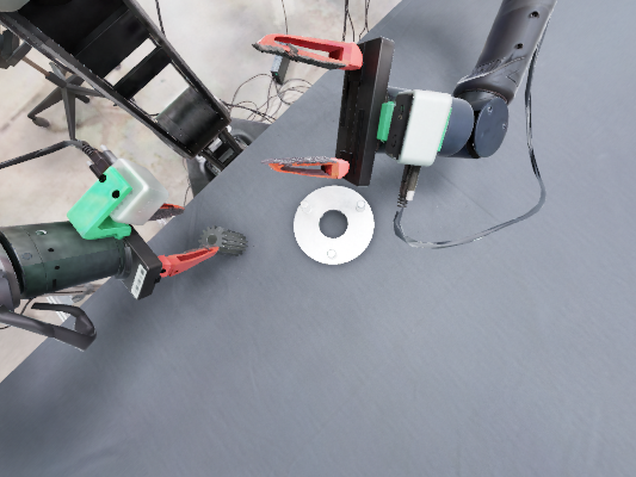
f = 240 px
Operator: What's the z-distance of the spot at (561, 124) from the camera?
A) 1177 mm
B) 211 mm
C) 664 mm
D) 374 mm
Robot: D
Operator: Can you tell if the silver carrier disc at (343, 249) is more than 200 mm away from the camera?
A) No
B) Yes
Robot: B
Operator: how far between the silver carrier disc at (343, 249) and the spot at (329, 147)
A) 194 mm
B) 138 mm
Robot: A
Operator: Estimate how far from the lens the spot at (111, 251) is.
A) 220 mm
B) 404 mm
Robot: A
